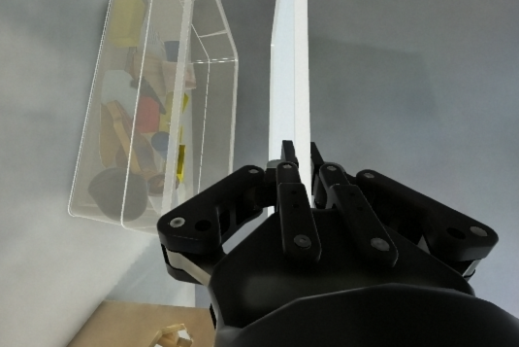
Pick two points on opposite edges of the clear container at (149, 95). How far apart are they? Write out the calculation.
Physical size: about 21.4 cm
Opposite edges: (93, 79), (235, 107)
Apparent size = sqrt((235 - 93)^2 + (107 - 79)^2) = 145 px
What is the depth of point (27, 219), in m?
0.192
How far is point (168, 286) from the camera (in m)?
0.417
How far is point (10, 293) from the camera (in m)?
0.180
